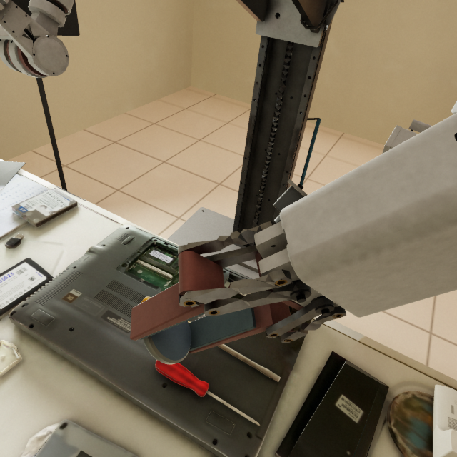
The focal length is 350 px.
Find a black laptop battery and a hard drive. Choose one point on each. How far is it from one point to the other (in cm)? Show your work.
Black laptop battery: pixel (315, 429), depth ≈ 41.7 cm
Hard drive: pixel (42, 203), depth ≈ 70.0 cm
Offset across the image ≈ 55.7 cm
Depth offset = 70.0 - 41.7 = 28.3 cm
Total distance = √(offset across the image² + depth offset²) = √(55.7² + 28.3²) = 62.5 cm
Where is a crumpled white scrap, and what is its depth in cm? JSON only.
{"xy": [33, 443], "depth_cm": 39.0}
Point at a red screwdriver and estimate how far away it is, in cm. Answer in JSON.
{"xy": [171, 370], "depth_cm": 42.8}
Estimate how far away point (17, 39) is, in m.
0.56
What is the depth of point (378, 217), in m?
0.13
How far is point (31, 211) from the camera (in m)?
0.68
